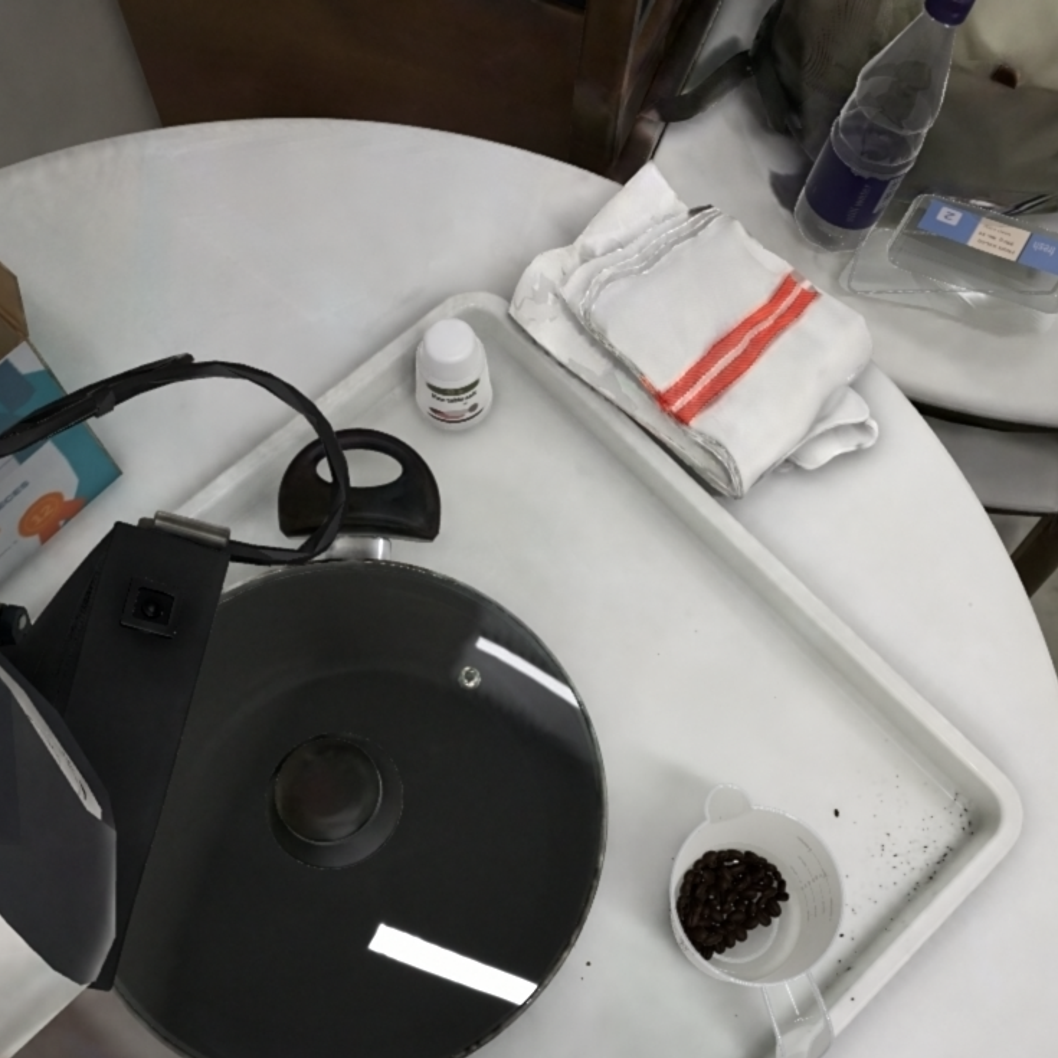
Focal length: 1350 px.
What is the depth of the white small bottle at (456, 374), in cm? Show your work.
Physical size ≈ 4.1 cm
Edge pixels: (416, 374), (487, 374)
Size in pixels = 487 − 416 = 71 px
Distance = focal length × physical size / size in pixels = 1350 × 4.1 / 71 = 78.0 cm
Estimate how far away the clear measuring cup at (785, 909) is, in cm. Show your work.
Physical size ≈ 8.4 cm
Edge pixels: (704, 971), (840, 869)
Size in pixels = √((840 − 704)² + (971 − 869)²) = 170 px
Distance = focal length × physical size / size in pixels = 1350 × 8.4 / 170 = 66.7 cm
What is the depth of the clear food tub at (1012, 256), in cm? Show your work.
Physical size ≈ 8.3 cm
Edge pixels: (954, 316), (982, 208)
Size in pixels = √((982 − 954)² + (316 − 208)²) = 112 px
Distance = focal length × physical size / size in pixels = 1350 × 8.3 / 112 = 100.0 cm
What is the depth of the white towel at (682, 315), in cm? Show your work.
Physical size ≈ 18.0 cm
Edge pixels: (581, 233), (813, 421)
Size in pixels = √((813 − 581)² + (421 − 233)²) = 299 px
Distance = focal length × physical size / size in pixels = 1350 × 18.0 / 299 = 81.3 cm
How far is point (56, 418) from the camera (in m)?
0.409
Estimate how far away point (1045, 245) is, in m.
0.994
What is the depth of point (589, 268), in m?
0.787
